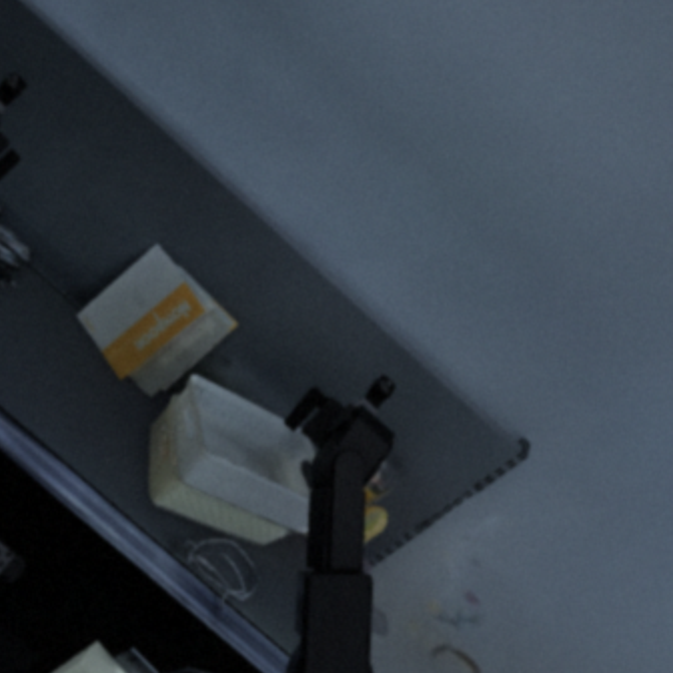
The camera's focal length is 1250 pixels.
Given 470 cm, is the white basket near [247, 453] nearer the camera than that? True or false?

True.

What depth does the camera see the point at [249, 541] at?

205 cm, roughly.

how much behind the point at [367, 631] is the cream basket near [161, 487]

Roughly 39 cm.

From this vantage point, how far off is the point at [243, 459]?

That's 208 cm.

